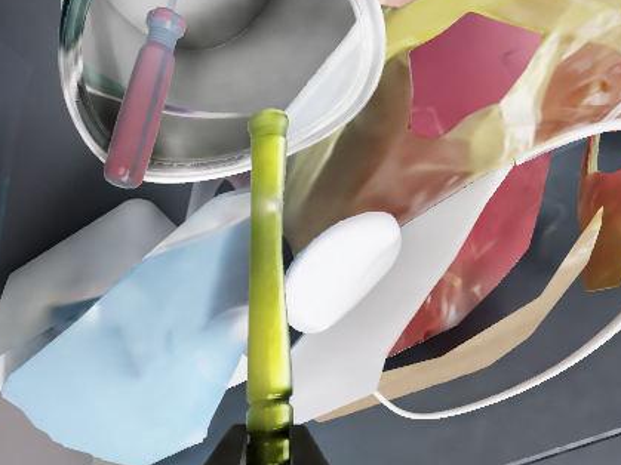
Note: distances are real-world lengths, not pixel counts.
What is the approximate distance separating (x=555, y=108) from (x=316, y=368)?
0.170 m

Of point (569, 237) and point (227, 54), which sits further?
point (569, 237)

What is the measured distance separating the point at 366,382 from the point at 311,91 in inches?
6.75

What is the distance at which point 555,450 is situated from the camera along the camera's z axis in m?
0.348

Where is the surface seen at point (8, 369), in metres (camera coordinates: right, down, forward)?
(-0.214, 0.097, 0.351)

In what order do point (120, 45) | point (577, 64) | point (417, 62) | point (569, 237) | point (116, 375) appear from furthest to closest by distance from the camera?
point (569, 237) > point (116, 375) > point (417, 62) > point (120, 45) > point (577, 64)

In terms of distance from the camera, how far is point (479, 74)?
0.293 metres

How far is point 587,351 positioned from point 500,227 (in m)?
0.090

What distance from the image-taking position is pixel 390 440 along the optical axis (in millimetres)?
395

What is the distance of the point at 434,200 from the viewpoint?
0.215 m

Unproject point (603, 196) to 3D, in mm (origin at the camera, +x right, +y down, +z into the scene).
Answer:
(150, -19, 283)

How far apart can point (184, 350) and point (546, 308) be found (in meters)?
0.220

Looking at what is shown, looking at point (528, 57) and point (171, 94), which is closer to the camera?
point (171, 94)

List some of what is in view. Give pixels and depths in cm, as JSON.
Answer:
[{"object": "yellow-green screwdriver", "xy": [266, 135], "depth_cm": 13.1}, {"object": "red handled screwdriver", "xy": [140, 105], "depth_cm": 16.3}]

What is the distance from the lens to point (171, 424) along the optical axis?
1.325ft

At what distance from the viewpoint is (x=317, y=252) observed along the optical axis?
0.192m

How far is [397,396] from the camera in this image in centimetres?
40.6

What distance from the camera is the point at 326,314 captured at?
0.228 m
